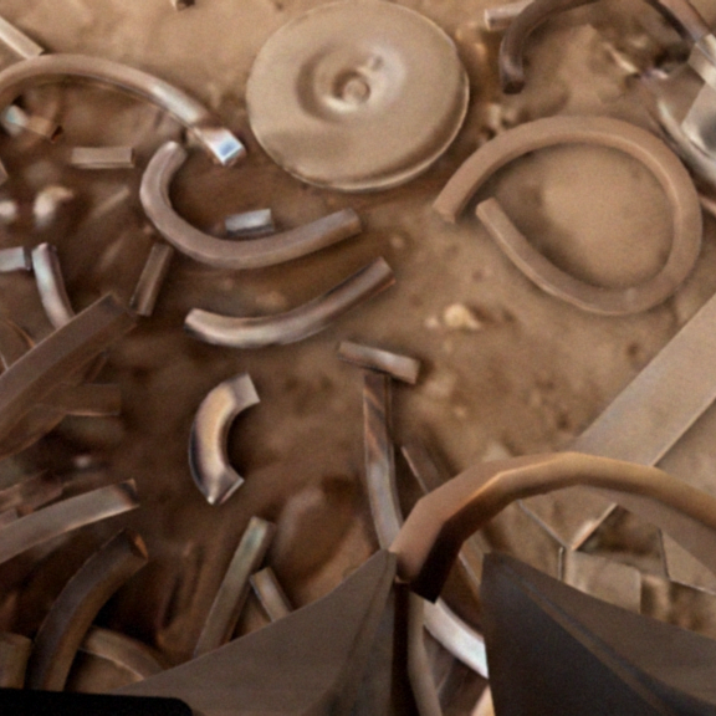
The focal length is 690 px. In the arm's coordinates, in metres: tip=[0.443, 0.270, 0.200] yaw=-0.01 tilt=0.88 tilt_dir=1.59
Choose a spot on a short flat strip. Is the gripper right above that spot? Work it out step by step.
Short flat strip: pixel (650, 433)
Going straight down, the gripper lands at: (430, 565)
Gap right in the picture ≈ 0.078 m
Gap up in the picture ≈ 0.045 m
Picture right, in the arm's axes = (cos(yaw), sin(yaw)) = (cos(-0.01), sin(-0.01)) = (1.000, -0.010)
Picture up, in the arm's axes = (-sin(yaw), cos(yaw)) = (0.010, 1.000)
Move = gap right × picture right + gap up × picture up = 0.078 × (1.000, -0.010) + 0.045 × (0.010, 1.000) = (0.078, 0.044) m
Target = tip + move = (0.443, 0.270) + (0.078, 0.044) = (0.521, 0.314) m
Length of the move = √(0.078² + 0.044²) = 0.090 m
Lined up (within 0.02 m)? 0.090 ≥ 0.02, so no
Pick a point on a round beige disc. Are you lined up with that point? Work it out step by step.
Round beige disc: pixel (395, 72)
Going straight down, the gripper lands at: (430, 565)
Gap right in the picture ≈ -0.013 m
Gap up in the picture ≈ 0.206 m
Picture right, in the arm's axes = (cos(yaw), sin(yaw)) = (cos(-0.01), sin(-0.01)) = (1.000, -0.010)
Picture up, in the arm's axes = (-sin(yaw), cos(yaw)) = (0.010, 1.000)
Move = gap right × picture right + gap up × picture up = -0.013 × (1.000, -0.010) + 0.206 × (0.010, 1.000) = (-0.011, 0.206) m
Target = tip + move = (0.443, 0.270) + (-0.011, 0.206) = (0.432, 0.476) m
Length of the move = √((-0.011)² + 0.206²) = 0.206 m
Lined up (within 0.02 m)? 0.206 ≥ 0.02, so no
